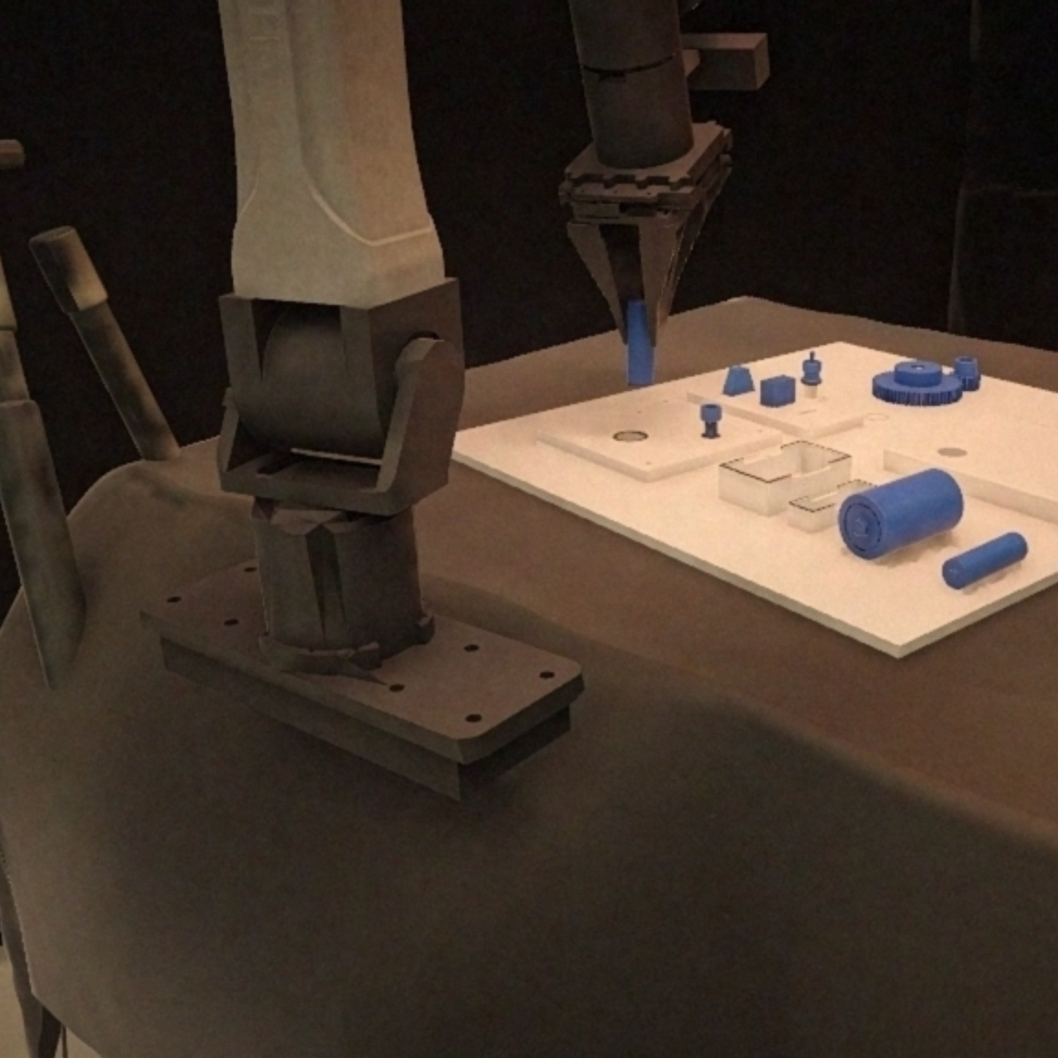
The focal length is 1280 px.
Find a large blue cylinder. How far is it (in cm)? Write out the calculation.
Position in the image: (882, 528)
Edges: (840, 534), (962, 493)
Size in the image = sqrt((962 - 840)^2 + (534 - 493)^2) = 129 px
True size ≈ 6.6 cm
Depth = focal length * true size / size in the image = 1280 * 6.6 / 129 = 65.5 cm
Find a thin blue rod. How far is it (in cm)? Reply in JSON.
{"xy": [994, 557], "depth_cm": 60.0}
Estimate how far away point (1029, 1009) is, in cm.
46.0
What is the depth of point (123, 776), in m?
0.643
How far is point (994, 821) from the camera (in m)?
0.446
